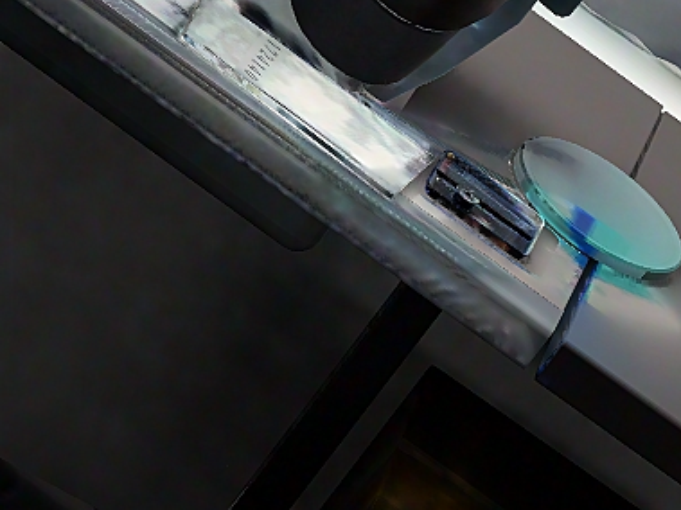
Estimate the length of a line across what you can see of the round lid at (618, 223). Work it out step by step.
True size ~ 15.0 cm
Edge pixels: (521, 146), (675, 269)
Size in the image = sqrt((675 - 521)**2 + (269 - 146)**2) = 197 px
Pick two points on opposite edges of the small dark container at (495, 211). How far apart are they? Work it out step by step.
True size ~ 9.3 cm
Edge pixels: (433, 167), (535, 241)
Size in the image = sqrt((535 - 433)**2 + (241 - 167)**2) = 126 px
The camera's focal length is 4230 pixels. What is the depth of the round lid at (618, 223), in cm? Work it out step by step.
Depth = focal length * true size / size in the image = 4230 * 15.0 / 197 = 322.1 cm
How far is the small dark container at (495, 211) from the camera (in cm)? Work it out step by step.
Depth = focal length * true size / size in the image = 4230 * 9.3 / 126 = 312.2 cm
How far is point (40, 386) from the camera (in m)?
3.708
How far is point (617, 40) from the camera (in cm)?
356.0
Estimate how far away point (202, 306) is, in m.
3.641
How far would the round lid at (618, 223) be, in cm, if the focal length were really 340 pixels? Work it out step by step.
Depth = focal length * true size / size in the image = 340 * 15.0 / 197 = 25.9 cm
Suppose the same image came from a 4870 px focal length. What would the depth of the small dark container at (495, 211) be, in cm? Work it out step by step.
Depth = focal length * true size / size in the image = 4870 * 9.3 / 126 = 359.5 cm
